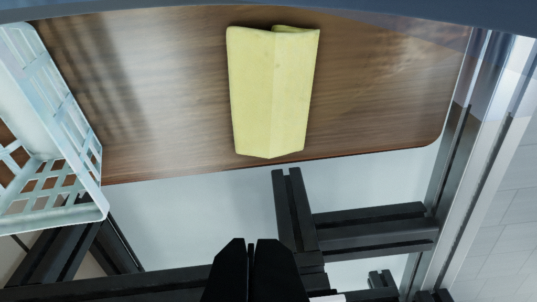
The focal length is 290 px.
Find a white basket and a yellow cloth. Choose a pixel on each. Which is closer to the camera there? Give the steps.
White basket: at (52, 138), depth: about 17.0 cm
Yellow cloth: at (266, 106), depth: about 22.3 cm
Compare the depths: 17.0 < 22.3
Closer: white basket
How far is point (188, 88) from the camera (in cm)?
22.7
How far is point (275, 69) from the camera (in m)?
0.21
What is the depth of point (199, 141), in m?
0.26
